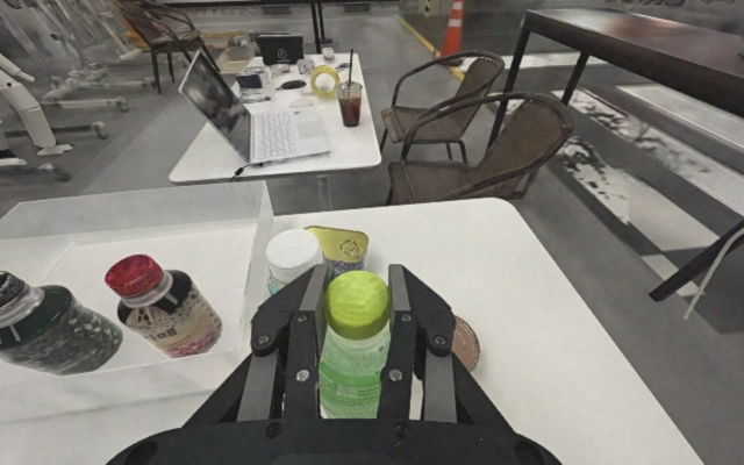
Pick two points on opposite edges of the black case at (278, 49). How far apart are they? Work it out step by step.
Actual size ~ 21.6 cm
Edges: (260, 50), (303, 49)
Size in the image = sqrt((303 - 260)**2 + (50 - 49)**2) = 43 px
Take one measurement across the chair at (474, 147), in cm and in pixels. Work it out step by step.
Actual size ~ 63.3 cm
Edges: (401, 151), (564, 143)
Size in the image = sqrt((564 - 401)**2 + (151 - 143)**2) = 163 px
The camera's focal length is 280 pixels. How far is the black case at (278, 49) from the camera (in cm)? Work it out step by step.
Distance = focal length * actual size / size in the image = 280 * 21.6 / 43 = 140.7 cm
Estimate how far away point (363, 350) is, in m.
0.133
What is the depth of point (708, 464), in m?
0.859
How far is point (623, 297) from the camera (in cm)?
126.6
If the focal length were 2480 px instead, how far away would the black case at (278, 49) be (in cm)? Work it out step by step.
Distance = focal length * actual size / size in the image = 2480 * 21.6 / 43 = 1245.8 cm
